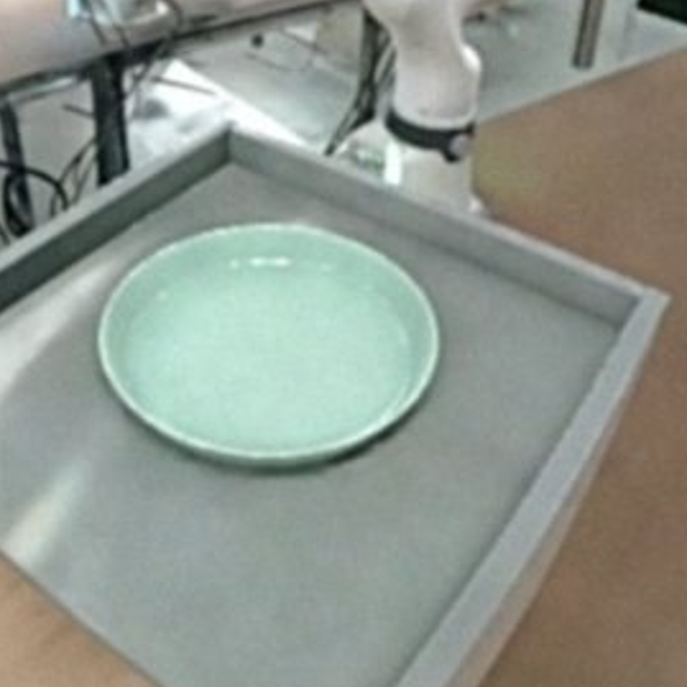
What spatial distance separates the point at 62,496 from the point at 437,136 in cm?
80.3

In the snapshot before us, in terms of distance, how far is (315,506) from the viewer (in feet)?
1.30

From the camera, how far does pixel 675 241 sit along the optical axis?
45.62 inches

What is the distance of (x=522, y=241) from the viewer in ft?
1.69

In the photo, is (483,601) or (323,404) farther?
(323,404)

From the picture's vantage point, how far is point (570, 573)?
0.75m

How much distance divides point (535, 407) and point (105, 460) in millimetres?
230

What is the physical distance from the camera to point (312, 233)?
0.52 m

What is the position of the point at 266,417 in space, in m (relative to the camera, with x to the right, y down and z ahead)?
(-0.039, 0.038, 0.429)

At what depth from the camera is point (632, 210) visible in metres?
1.21

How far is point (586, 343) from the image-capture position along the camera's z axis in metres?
0.49

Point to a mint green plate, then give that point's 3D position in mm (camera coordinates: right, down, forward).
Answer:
(243,335), at (-57, -4, 474)

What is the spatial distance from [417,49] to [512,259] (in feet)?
1.79

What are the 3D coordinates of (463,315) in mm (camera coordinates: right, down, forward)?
(73, -16, 504)

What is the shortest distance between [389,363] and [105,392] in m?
0.16

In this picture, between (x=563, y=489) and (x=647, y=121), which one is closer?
(x=563, y=489)

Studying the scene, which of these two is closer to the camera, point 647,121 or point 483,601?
point 483,601

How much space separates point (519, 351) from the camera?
484 millimetres
